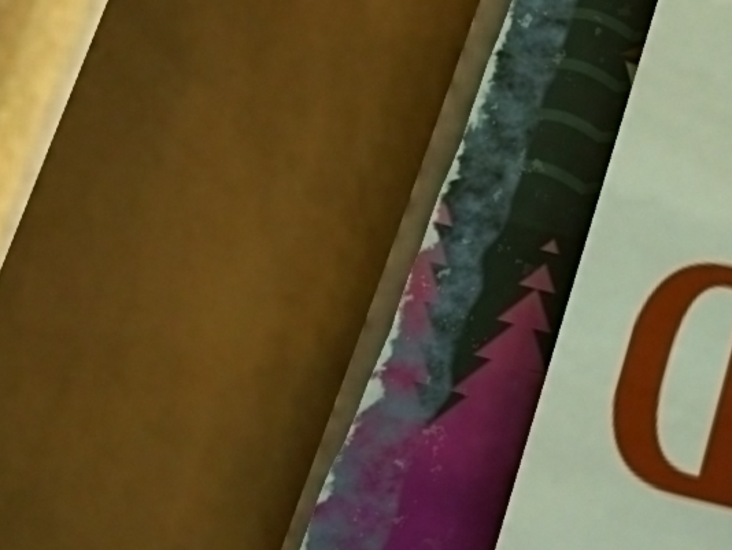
(1) What's the depth to the spot at pixel (527, 312) (m)?
Solution: 0.345 m
(2) Say how far the spot at pixel (277, 210) is from the spot at pixel (675, 248). I need it in m.
Solution: 0.073 m
(3) Camera-to-spot at pixel (506, 431) range (m)?
Solution: 0.338 m
(4) So how far away from us is the spot at pixel (675, 248) in this picture (m)?
Solution: 0.325 m
(5) Please give distance of the spot at pixel (420, 421) from the spot at pixel (527, 312). I need it in m.
Solution: 0.014 m
